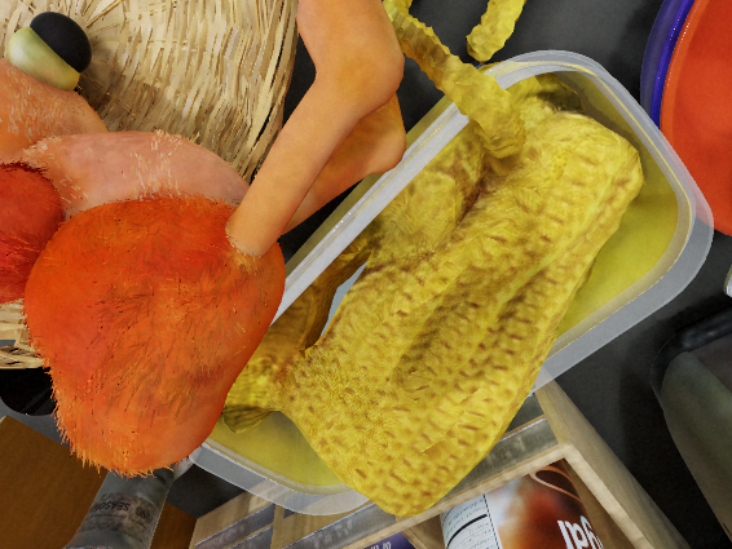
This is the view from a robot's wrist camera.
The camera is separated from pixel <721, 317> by 24.1 cm.
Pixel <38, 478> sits 28.9 cm from the camera.
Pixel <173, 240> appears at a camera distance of 12.0 cm.
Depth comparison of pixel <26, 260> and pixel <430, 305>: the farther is pixel <430, 305>.
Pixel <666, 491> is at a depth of 36.3 cm.
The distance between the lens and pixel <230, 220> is 12.7 cm.
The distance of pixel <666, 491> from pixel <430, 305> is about 33.2 cm.
